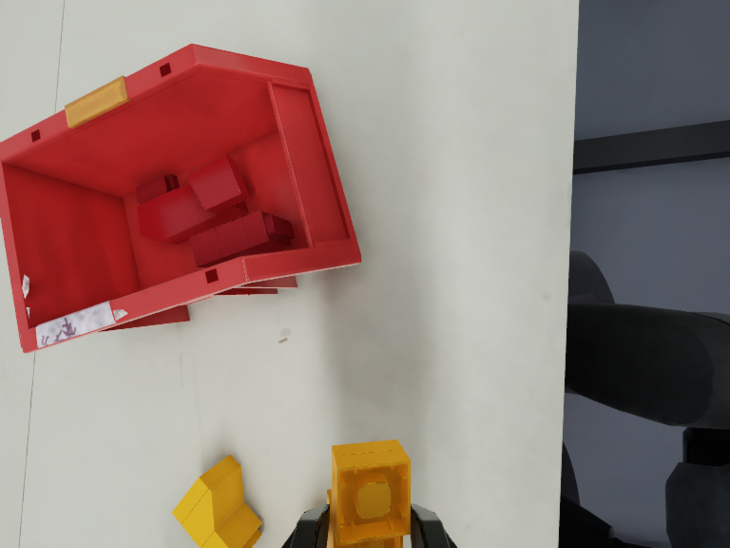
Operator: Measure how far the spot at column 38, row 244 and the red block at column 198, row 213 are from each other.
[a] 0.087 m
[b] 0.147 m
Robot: [a] 0.087 m
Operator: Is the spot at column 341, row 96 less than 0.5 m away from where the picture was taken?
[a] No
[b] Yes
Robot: [b] Yes
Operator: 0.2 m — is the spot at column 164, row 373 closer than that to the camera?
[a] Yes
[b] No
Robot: [b] No
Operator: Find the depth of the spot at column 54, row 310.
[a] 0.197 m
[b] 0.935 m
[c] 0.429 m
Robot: [a] 0.197 m
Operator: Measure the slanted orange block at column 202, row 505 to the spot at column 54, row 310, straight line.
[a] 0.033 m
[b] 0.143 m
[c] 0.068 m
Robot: [b] 0.143 m
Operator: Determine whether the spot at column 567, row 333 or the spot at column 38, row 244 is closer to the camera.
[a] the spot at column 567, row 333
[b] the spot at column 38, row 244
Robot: [b] the spot at column 38, row 244
